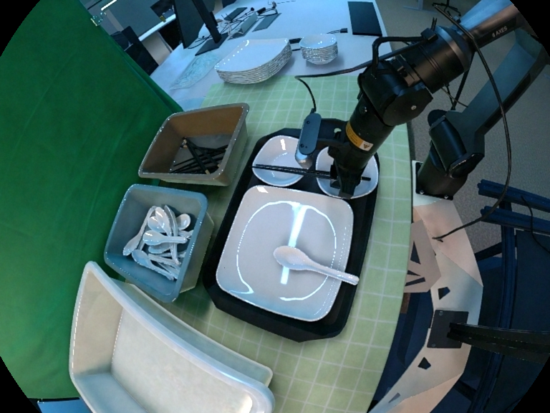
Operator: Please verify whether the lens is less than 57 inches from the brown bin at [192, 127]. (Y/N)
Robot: Y
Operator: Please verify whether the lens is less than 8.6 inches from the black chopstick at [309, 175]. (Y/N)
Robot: N
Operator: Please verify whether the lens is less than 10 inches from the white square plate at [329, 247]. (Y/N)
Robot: N
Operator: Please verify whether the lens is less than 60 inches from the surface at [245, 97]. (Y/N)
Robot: Y
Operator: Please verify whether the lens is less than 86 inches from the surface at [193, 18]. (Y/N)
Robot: Y
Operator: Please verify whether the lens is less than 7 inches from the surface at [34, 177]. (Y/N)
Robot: N
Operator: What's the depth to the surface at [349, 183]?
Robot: 12.3 inches.
